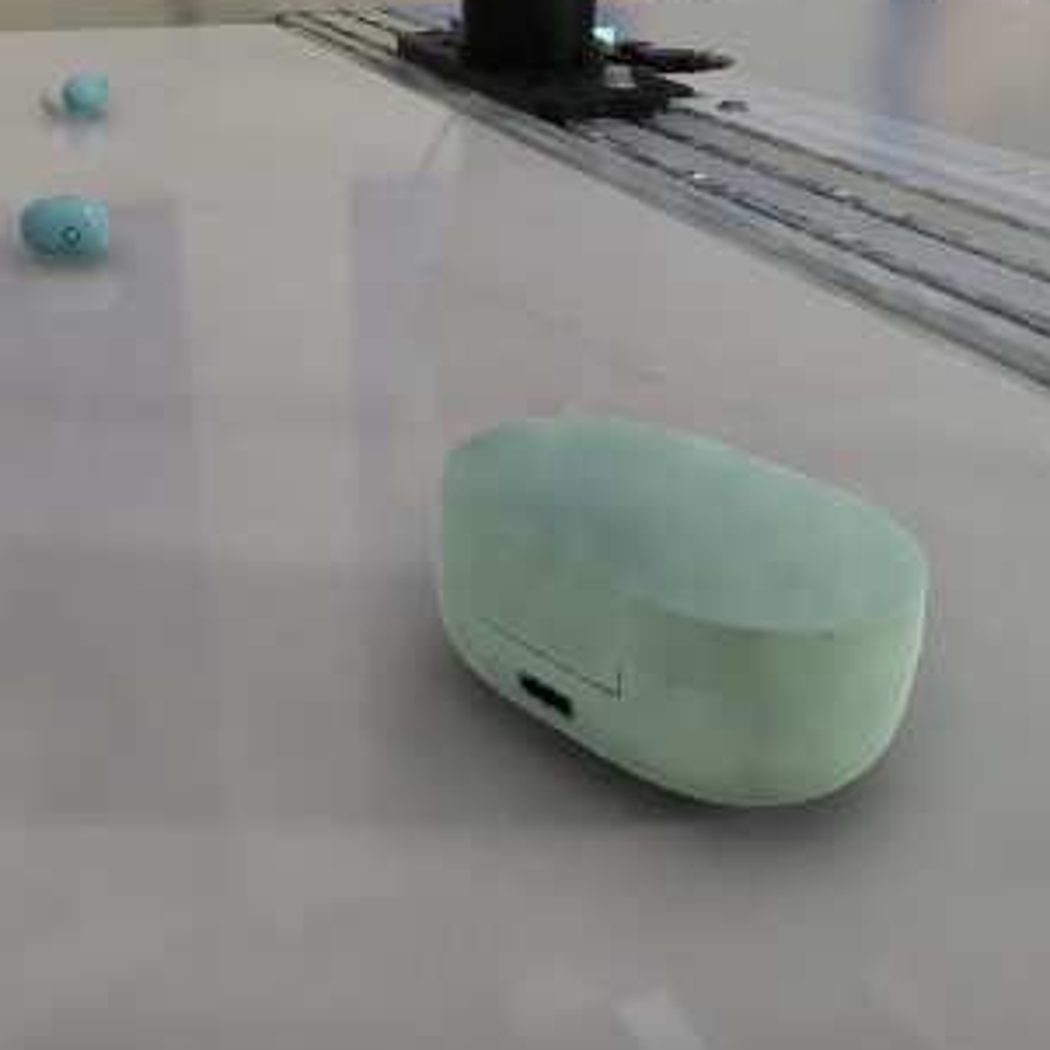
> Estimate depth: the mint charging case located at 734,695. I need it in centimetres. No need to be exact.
12 centimeters.
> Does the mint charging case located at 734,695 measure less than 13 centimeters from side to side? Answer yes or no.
Yes.
